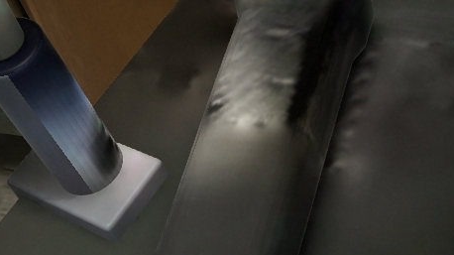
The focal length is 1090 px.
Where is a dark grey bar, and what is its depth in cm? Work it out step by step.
Position in the image: (306, 58)
Edges: (184, 169), (311, 208)
Size in the image = √((311 − 184)² + (208 − 169)²) = 133 px
Real size ≈ 4.4 cm
Depth = focal length × real size ÷ size in the image = 1090 × 4.4 ÷ 133 = 36.1 cm
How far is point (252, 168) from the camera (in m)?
0.35
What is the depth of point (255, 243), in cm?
33.5
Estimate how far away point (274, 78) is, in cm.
36.8
